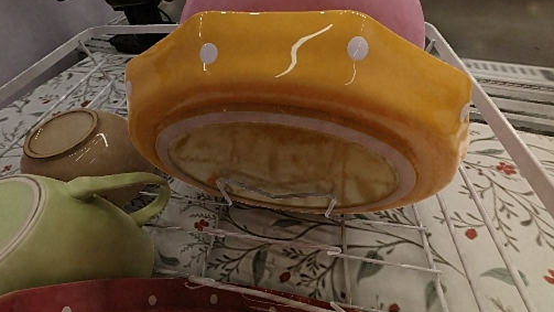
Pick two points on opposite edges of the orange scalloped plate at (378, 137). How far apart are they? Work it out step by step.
Real size: about 13.3 cm
Opposite edges: (127, 111), (468, 111)
Apparent size = 468 - 127 = 341 px
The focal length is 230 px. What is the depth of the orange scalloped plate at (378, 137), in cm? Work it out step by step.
Distance from the camera = focal length * real size / apparent size = 230 * 13.3 / 341 = 9.0 cm
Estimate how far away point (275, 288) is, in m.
0.188
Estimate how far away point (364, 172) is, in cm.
11.5
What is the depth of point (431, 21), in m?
0.463
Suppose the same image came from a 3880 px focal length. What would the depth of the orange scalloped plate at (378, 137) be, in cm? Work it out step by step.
Distance from the camera = focal length * real size / apparent size = 3880 * 13.3 / 341 = 151.3 cm
